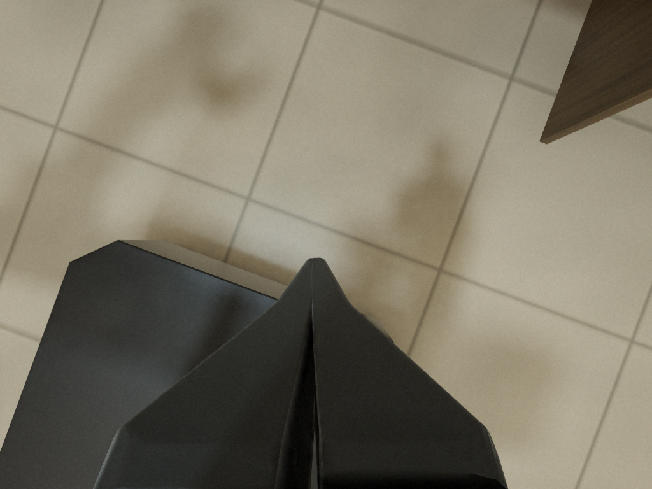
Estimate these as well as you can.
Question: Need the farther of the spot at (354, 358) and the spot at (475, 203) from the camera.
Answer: The spot at (475, 203) sits farther back.

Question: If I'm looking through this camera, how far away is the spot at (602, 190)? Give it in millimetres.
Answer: It's roughly 993 mm from the lens.

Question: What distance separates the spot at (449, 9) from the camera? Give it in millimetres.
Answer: That's 991 mm.

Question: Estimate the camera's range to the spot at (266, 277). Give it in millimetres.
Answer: Its depth is about 995 mm.

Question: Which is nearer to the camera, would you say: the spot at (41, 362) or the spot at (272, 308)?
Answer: The spot at (272, 308) is closer.

